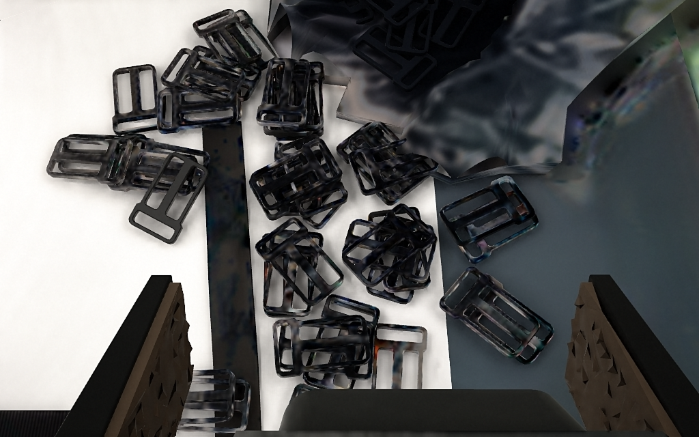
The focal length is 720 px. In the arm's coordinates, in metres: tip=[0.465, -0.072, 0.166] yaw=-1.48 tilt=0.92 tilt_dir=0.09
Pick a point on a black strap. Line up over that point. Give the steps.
Black strap: pixel (219, 143)
Going straight down, the gripper lands at: (365, 436)
Offset right in the picture ~ -0.062 m
Offset up in the picture ~ 0.124 m
Picture right, in the arm's axes = (cos(yaw), sin(yaw)) = (cos(-1.48), sin(-1.48)) = (0.091, -0.996)
Picture up, in the arm's axes = (-sin(yaw), cos(yaw)) = (0.996, 0.091)
Move = offset right * picture right + offset up * picture up = -0.062 * (0.091, -0.996) + 0.124 * (0.996, 0.091) = (0.118, 0.073) m
Goal = tip + move = (0.465, -0.072) + (0.118, 0.073) = (0.583, 0.001) m
Length of the move = sqrt(0.118**2 + 0.073**2) = 0.139 m
Already lined up (within 0.02 m)? 0.139 >= 0.02, so no
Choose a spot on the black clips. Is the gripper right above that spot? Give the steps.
Black clips: pixel (318, 78)
Going straight down, the gripper lands at: (365, 436)
Offset right in the picture ~ -0.019 m
Offset up in the picture ~ 0.153 m
Picture right, in the arm's axes = (cos(yaw), sin(yaw)) = (cos(-1.48), sin(-1.48)) = (0.091, -0.996)
Picture up, in the arm's axes = (-sin(yaw), cos(yaw)) = (0.996, 0.091)
Move = offset right * picture right + offset up * picture up = -0.019 * (0.091, -0.996) + 0.153 * (0.996, 0.091) = (0.151, 0.033) m
Goal = tip + move = (0.465, -0.072) + (0.151, 0.033) = (0.616, -0.039) m
Length of the move = sqrt(0.151**2 + 0.033**2) = 0.155 m
Lined up (within 0.02 m)? 0.155 >= 0.02, so no
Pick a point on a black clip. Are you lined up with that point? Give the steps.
Black clip: pixel (127, 180)
Going straight down, the gripper lands at: (365, 436)
Offset right in the picture ~ -0.098 m
Offset up in the picture ~ 0.102 m
Picture right, in the arm's axes = (cos(yaw), sin(yaw)) = (cos(-1.48), sin(-1.48)) = (0.091, -0.996)
Picture up, in the arm's axes = (-sin(yaw), cos(yaw)) = (0.996, 0.091)
Move = offset right * picture right + offset up * picture up = -0.098 * (0.091, -0.996) + 0.102 * (0.996, 0.091) = (0.093, 0.107) m
Goal = tip + move = (0.465, -0.072) + (0.093, 0.107) = (0.558, 0.035) m
Length of the move = sqrt(0.093**2 + 0.107**2) = 0.142 m
Lined up (within 0.02 m)? 0.142 >= 0.02, so no
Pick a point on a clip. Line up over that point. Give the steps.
Clip: pixel (362, 5)
Going straight down, the gripper lands at: (365, 436)
Offset right in the picture ~ 0.000 m
Offset up in the picture ~ 0.189 m
Picture right, in the arm's axes = (cos(yaw), sin(yaw)) = (cos(-1.48), sin(-1.48)) = (0.091, -0.996)
Picture up, in the arm's axes = (-sin(yaw), cos(yaw)) = (0.996, 0.091)
Move = offset right * picture right + offset up * picture up = 0.000 * (0.091, -0.996) + 0.189 * (0.996, 0.091) = (0.188, 0.017) m
Goal = tip + move = (0.465, -0.072) + (0.188, 0.017) = (0.653, -0.055) m
Length of the move = sqrt(0.188**2 + 0.017**2) = 0.189 m
Already lined up (within 0.02 m)? 0.189 >= 0.02, so no
